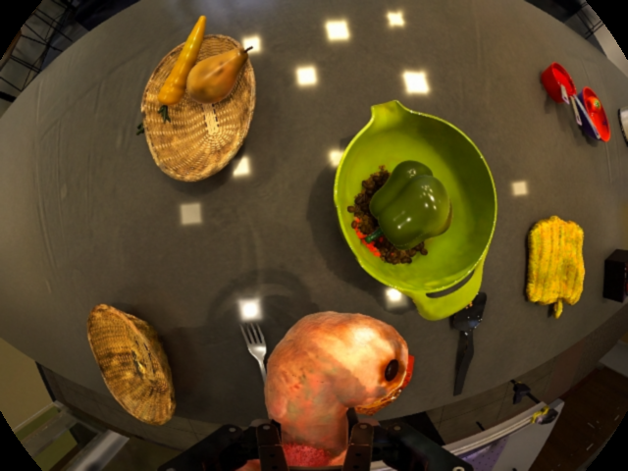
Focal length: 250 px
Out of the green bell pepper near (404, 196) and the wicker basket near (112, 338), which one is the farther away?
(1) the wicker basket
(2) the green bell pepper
(1)
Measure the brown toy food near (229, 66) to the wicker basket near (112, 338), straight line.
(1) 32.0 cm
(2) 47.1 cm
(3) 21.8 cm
(2)
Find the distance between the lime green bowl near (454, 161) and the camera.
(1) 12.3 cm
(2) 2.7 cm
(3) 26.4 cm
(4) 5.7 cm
(3)
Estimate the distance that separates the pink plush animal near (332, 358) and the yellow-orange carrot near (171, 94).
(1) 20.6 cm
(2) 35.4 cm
(2)
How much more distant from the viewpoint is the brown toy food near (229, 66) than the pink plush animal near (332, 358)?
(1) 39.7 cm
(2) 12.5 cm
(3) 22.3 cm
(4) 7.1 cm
(2)
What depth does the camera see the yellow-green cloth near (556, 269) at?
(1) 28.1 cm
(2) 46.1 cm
(1)
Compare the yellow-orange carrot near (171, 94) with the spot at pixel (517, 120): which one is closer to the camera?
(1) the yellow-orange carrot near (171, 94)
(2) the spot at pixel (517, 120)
(1)
